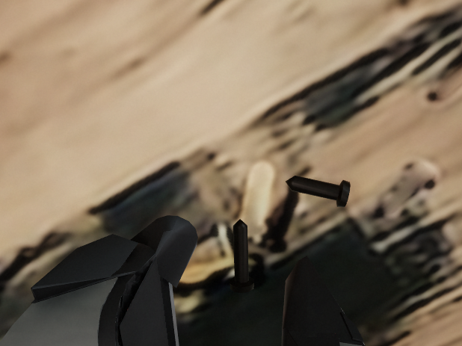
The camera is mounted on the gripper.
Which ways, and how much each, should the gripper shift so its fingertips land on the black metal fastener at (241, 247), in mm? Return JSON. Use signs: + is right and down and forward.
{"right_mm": 1, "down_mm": -5, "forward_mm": 9}
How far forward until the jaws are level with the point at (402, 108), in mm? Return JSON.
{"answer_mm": 19}
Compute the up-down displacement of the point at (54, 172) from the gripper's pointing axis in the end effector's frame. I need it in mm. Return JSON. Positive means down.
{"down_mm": -22}
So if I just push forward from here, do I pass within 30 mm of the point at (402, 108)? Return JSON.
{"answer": false}
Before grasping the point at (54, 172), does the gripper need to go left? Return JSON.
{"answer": true}
